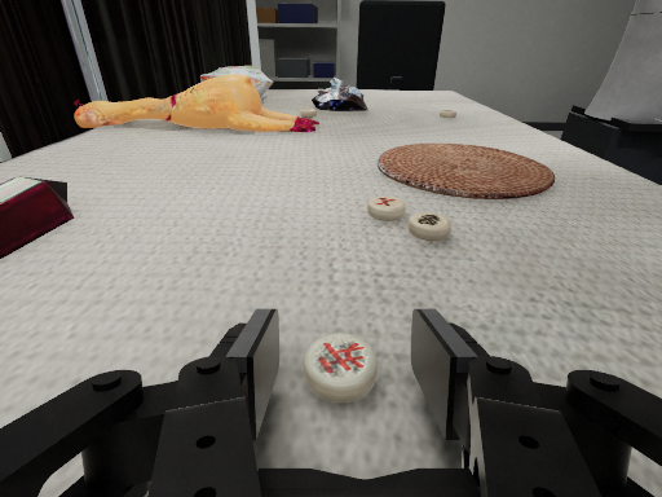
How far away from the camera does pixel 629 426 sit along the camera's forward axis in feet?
0.200

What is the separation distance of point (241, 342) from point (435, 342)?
5.1cm

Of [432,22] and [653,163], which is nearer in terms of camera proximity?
[653,163]

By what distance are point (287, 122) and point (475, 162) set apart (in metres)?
0.245

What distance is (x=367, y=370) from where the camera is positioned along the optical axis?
0.121 meters

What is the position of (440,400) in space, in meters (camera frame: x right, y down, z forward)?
(0.028, 0.039, 0.092)

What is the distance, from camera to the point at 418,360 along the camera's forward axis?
0.114 m

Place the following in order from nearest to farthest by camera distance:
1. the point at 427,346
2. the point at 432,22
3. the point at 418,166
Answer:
the point at 427,346
the point at 418,166
the point at 432,22

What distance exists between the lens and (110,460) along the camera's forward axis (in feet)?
0.224

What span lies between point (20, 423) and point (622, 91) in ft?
2.408

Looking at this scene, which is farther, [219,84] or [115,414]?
[219,84]

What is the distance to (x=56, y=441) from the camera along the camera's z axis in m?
0.055

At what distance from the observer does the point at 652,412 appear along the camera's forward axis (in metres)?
0.063

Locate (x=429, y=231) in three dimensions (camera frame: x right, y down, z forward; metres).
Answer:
(0.059, -0.010, 0.215)

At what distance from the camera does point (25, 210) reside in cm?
21.3

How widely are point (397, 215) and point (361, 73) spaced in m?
1.774

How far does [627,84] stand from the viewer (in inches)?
20.99
